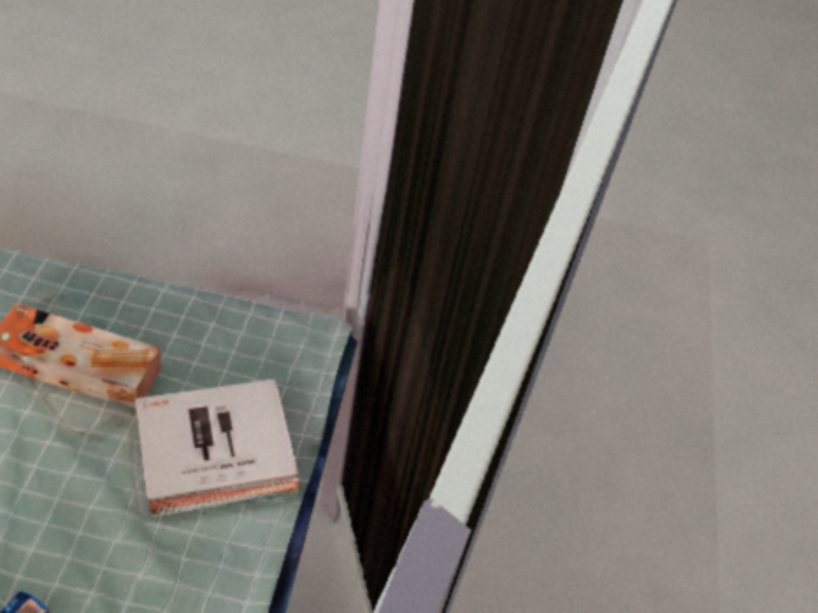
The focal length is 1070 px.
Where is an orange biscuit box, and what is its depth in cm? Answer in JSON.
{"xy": [16, 338], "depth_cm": 150.8}
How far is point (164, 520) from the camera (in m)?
1.430
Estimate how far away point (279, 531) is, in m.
1.446
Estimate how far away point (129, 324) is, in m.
1.617
